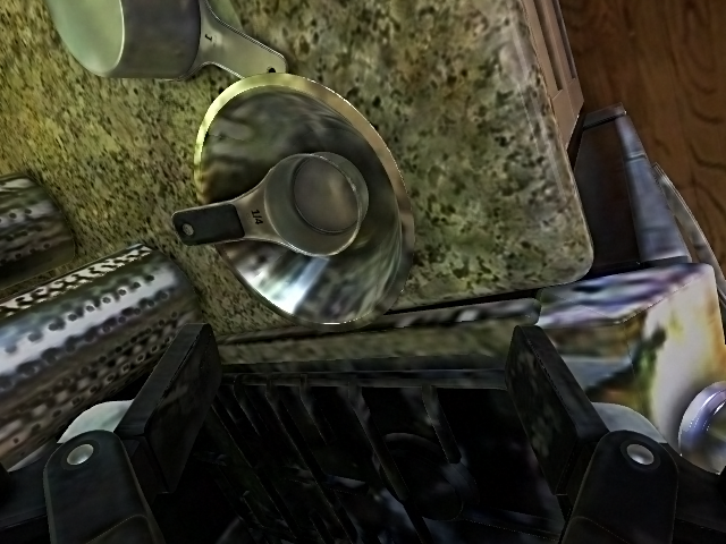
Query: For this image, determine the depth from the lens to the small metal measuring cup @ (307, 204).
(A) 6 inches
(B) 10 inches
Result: B
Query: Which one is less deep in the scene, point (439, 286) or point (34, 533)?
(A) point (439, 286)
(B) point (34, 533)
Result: B
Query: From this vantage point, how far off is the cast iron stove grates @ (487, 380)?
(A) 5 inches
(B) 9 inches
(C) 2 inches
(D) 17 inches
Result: B
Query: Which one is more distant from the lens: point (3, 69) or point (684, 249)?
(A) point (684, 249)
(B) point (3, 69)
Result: B
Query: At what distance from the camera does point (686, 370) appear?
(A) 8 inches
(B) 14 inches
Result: A
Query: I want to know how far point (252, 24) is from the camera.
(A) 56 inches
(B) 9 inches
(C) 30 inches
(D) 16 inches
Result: B
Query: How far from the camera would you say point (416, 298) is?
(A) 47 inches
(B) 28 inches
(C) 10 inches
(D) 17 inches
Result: C
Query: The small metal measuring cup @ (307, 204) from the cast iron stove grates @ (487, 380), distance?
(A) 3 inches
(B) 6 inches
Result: B
